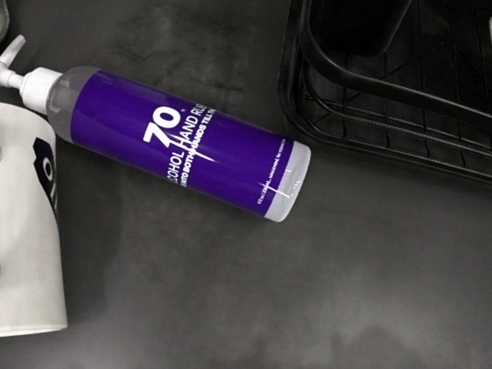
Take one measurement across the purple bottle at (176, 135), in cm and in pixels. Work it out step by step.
Physical size ≈ 4.5 cm
Edge pixels: (161, 177), (190, 100)
Size in the image = sqrt((190 - 161)^2 + (177 - 100)^2) = 82 px
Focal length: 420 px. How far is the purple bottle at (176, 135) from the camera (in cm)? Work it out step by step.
Distance from the camera = focal length * physical size / size in the image = 420 * 4.5 / 82 = 23.0 cm
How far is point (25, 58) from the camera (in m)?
0.24
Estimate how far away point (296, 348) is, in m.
0.25
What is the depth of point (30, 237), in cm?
16.2
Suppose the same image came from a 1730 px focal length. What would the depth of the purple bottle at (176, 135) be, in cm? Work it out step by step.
Distance from the camera = focal length * physical size / size in the image = 1730 * 4.5 / 82 = 94.9 cm
